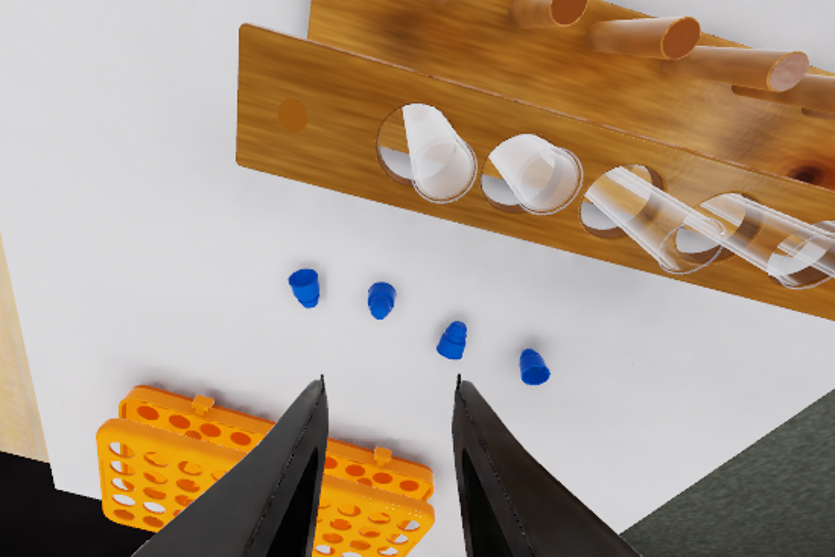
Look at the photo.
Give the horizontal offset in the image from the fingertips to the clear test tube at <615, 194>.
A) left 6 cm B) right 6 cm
B)
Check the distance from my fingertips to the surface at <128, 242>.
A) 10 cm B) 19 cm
B)
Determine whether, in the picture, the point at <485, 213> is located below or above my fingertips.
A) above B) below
A)
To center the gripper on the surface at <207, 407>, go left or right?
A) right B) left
B)
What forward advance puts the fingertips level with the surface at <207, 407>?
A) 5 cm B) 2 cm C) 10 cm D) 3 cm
C)
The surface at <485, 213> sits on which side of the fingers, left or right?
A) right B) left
A)
